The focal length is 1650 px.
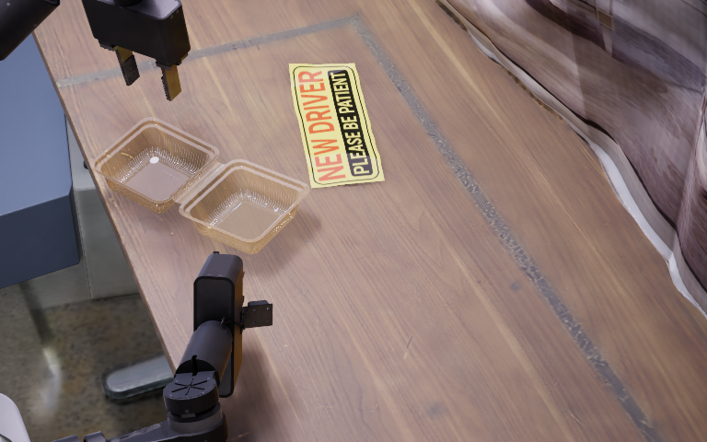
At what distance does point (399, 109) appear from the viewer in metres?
2.354

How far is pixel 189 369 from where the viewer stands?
173.7 cm

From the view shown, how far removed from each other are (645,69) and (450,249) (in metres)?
0.340

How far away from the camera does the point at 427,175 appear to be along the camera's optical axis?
7.371 ft

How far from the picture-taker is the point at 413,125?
7.633 feet

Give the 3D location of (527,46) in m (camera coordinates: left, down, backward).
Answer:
(-0.238, -0.239, -2.263)

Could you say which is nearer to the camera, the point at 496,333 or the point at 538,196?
the point at 496,333

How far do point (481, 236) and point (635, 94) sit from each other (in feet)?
0.884

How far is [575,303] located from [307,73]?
1.911 feet

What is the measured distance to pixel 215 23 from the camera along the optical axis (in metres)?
2.509

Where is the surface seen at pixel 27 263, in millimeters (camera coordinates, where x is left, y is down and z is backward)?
(654, 86, -3308)

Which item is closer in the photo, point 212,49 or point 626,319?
point 626,319

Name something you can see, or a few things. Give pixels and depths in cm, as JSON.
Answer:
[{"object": "clear clamshell container", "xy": [229, 216], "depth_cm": 218.0}]

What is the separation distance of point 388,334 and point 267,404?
0.184 meters

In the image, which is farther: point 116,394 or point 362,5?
point 116,394

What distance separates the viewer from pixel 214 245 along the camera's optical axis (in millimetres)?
2143

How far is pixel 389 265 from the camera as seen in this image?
2.115 metres

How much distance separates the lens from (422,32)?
98.10 inches
